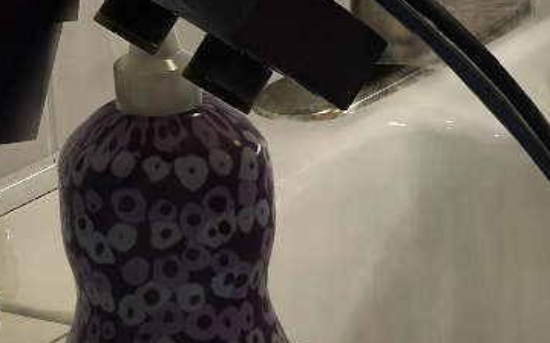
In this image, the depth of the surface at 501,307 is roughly 1.58 m.
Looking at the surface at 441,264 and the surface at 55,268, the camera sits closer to the surface at 55,268.
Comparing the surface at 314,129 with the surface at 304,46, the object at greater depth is the surface at 314,129.
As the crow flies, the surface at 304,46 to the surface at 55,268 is 0.67 m.
